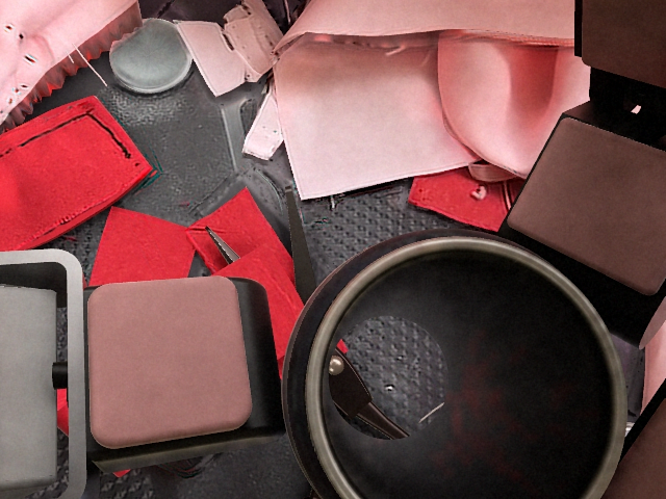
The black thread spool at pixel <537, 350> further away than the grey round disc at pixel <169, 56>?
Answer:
no
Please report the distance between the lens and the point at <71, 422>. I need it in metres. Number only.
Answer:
0.074
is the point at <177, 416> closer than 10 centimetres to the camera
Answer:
yes
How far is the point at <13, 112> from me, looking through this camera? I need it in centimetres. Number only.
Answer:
23.1
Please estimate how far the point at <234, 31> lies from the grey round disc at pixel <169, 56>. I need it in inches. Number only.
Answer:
1.2
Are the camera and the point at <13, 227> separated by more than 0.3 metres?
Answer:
no
